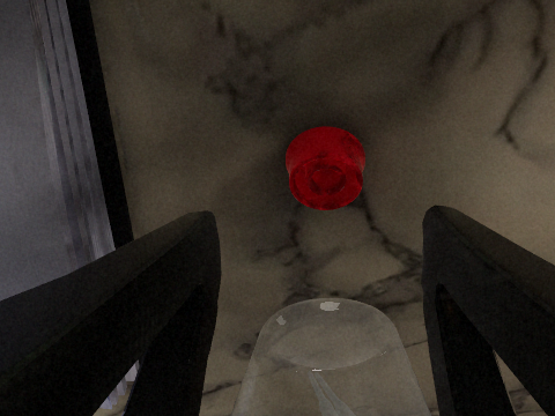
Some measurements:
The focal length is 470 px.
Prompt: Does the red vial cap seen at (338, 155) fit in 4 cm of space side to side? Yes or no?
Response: yes

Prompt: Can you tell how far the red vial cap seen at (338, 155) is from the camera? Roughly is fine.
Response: Its depth is about 0.10 m.

